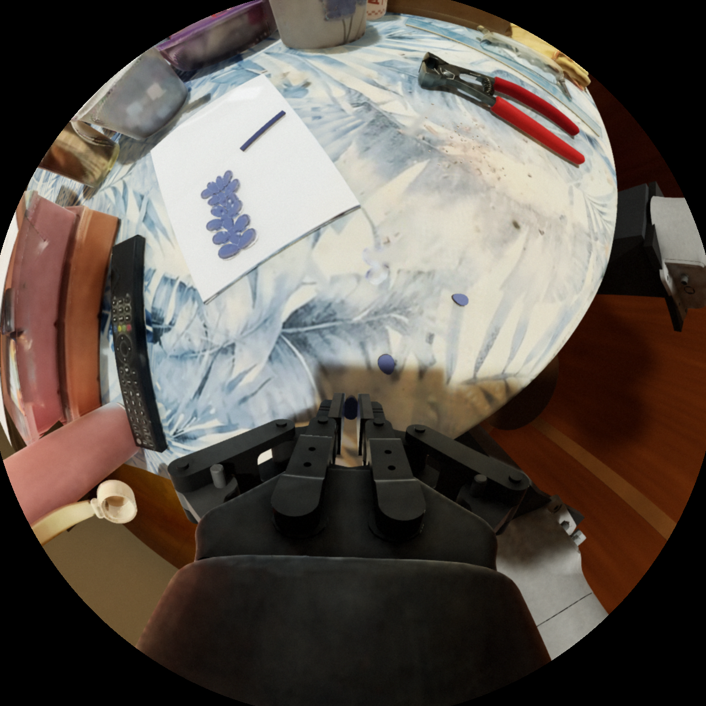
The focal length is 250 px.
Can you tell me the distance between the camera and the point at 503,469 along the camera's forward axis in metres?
0.073

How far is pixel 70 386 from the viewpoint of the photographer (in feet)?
0.485

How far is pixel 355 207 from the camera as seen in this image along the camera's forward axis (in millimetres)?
166

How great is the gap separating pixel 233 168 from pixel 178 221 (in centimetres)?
6.8

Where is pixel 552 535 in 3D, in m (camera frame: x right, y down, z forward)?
(0.222, 0.203, 0.163)

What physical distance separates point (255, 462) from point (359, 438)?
0.176 ft

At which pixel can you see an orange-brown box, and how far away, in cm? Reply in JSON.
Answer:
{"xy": [75, 316], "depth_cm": 14.2}

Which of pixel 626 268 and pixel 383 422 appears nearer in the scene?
pixel 383 422

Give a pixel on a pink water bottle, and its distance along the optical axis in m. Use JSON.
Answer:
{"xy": [95, 455], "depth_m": 0.136}

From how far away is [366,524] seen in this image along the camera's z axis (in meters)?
0.056

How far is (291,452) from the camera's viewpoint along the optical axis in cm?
10.3

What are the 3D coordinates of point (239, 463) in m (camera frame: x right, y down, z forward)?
(-0.042, 0.041, 0.081)

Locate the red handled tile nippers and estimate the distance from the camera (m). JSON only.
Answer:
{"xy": [424, 79], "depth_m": 0.127}

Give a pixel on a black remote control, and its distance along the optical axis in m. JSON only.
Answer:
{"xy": [133, 274], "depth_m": 0.162}

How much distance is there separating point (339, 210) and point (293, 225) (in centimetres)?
3.6

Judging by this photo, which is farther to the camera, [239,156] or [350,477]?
[239,156]

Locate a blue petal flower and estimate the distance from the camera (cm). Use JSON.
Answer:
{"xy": [234, 204], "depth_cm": 16.1}

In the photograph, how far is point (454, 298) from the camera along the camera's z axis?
0.176 metres

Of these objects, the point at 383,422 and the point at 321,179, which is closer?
the point at 383,422

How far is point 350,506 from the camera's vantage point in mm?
62

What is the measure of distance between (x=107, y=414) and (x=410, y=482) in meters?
0.302

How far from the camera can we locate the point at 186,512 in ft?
0.213
